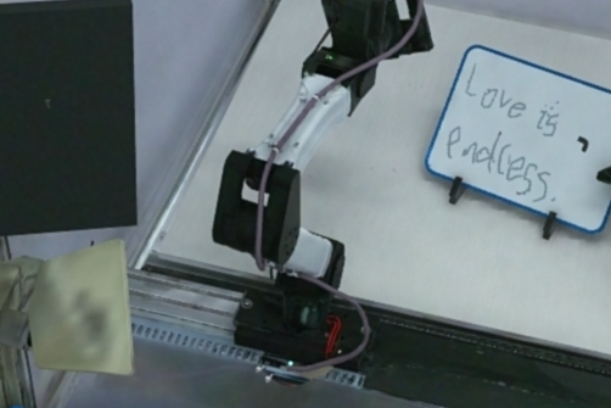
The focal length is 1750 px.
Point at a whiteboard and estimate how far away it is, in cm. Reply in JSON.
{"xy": [506, 116], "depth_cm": 265.7}
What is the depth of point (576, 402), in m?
2.395
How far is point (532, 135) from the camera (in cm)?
264.1
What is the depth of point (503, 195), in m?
2.646
